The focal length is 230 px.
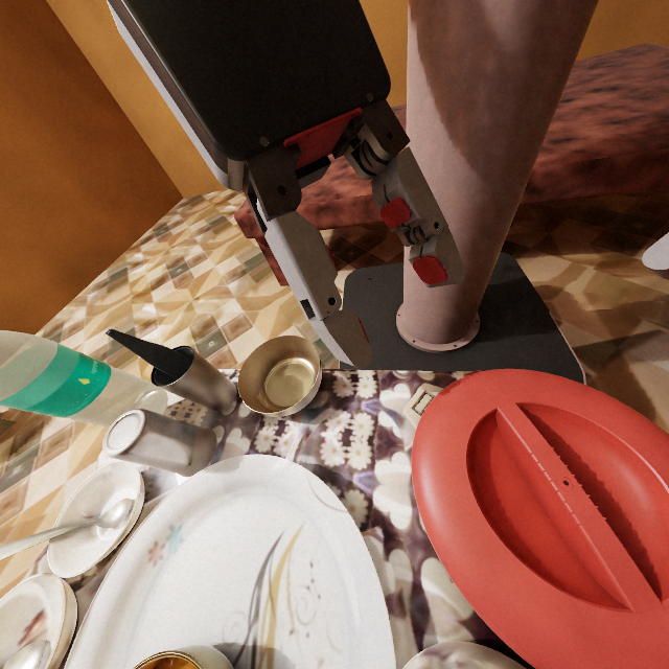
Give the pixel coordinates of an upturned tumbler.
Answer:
(137, 428)

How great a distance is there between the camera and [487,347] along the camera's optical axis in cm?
51.7

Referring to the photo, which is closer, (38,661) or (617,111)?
(38,661)

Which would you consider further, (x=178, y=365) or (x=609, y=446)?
(x=178, y=365)

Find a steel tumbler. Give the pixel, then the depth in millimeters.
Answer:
(198, 382), 301 millimeters

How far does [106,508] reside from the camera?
12.38 inches

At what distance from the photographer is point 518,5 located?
0.174 meters

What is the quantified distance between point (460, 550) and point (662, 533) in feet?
0.391

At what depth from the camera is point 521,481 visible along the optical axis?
178 mm

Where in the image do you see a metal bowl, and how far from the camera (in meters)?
(264, 382), 0.377 meters

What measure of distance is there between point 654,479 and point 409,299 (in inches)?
14.95

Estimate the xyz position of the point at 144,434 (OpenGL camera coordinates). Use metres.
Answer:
(-0.200, -0.105, -0.246)

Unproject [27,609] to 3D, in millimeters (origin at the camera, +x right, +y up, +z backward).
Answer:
(-342, -307, -260)

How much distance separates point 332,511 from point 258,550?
0.322 ft

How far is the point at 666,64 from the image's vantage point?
0.800 metres

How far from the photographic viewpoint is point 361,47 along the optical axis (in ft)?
0.530

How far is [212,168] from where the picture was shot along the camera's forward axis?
0.159 m

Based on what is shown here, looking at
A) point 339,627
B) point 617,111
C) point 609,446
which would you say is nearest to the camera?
point 609,446

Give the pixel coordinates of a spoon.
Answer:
[24, 544]

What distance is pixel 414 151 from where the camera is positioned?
0.941 ft

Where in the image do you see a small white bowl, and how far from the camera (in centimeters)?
(33, 616), 26.1 centimeters

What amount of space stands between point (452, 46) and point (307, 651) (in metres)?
0.540
